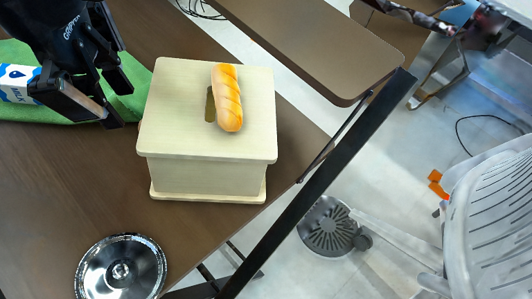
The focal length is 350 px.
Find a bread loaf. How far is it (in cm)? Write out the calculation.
Location: (229, 109)
Edge pixels: (214, 99), (239, 95)
Span in the image = √((239 - 214)² + (99 - 95)²) = 25 px
Real span ≈ 2.9 cm
Distance from the camera = focal length · real span / span in the image = 350 · 2.9 / 25 = 40.6 cm
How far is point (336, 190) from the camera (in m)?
1.32
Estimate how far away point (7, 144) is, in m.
0.46
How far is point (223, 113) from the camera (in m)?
0.38
